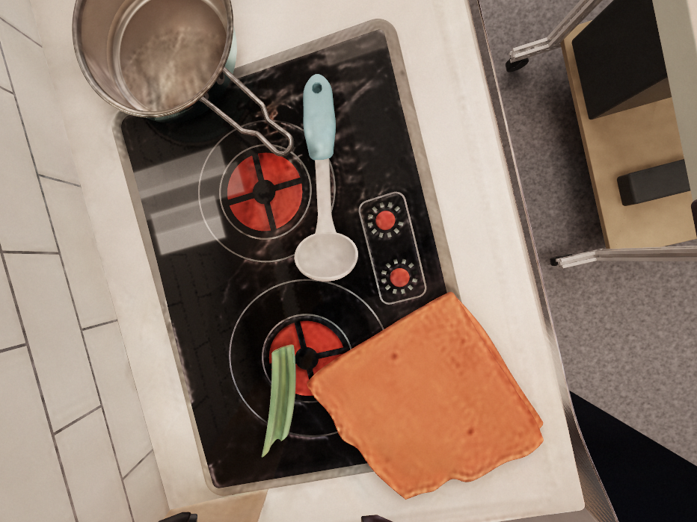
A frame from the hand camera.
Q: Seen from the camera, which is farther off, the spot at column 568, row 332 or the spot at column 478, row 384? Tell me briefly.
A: The spot at column 568, row 332.
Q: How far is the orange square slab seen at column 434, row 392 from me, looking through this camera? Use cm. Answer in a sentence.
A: It's 22.4 cm away.
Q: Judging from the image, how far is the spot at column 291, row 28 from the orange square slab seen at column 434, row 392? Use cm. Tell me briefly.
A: Around 24.8 cm.
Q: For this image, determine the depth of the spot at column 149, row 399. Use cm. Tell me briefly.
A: 23.2 cm, roughly.
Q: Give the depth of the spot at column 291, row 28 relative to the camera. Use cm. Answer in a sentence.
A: It's 23.3 cm away.
